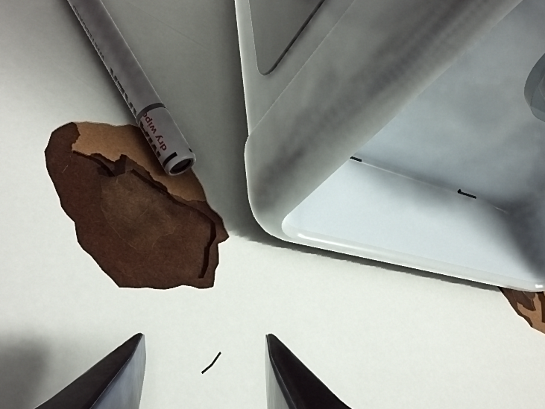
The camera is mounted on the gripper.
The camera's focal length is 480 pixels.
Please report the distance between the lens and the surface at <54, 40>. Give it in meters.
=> The estimated depth of the surface at <54, 40> from the camera is 0.243 metres.
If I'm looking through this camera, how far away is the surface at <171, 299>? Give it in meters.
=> The camera sees the surface at <171, 299> at a depth of 0.202 metres.
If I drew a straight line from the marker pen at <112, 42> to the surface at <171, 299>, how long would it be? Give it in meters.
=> In the real scene, the marker pen at <112, 42> and the surface at <171, 299> are separated by 0.134 metres, point to point.
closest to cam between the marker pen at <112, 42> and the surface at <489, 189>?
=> Of the marker pen at <112, 42> and the surface at <489, 189>, the camera is closer to the marker pen at <112, 42>.
